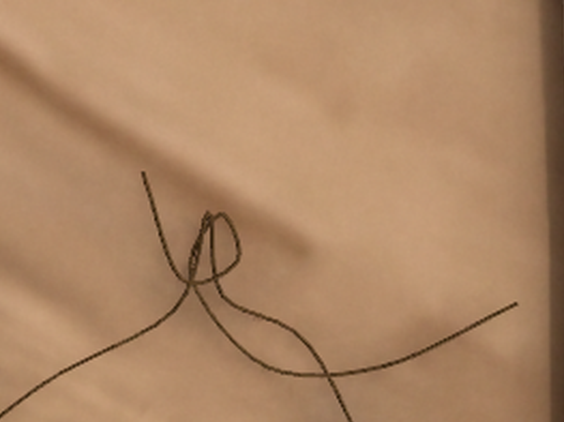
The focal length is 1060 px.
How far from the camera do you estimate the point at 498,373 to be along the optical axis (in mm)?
101

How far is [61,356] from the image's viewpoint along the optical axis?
0.10 meters

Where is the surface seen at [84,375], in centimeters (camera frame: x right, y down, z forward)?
(-1.9, 1.6, 9.8)

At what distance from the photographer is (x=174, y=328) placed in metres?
0.10

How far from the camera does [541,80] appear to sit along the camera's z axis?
3.59 inches

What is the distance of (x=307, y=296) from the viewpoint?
0.10m

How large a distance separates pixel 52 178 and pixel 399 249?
0.103 ft

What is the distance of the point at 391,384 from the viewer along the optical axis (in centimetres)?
10.1

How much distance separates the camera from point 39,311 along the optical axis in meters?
0.10

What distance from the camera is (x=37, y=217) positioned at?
0.09 meters

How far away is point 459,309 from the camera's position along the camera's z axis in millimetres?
99

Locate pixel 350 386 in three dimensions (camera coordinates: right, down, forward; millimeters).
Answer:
(7, 17, 101)

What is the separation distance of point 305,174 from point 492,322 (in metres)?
0.02

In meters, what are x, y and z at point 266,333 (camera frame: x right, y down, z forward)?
(-0.001, 0.011, 0.098)
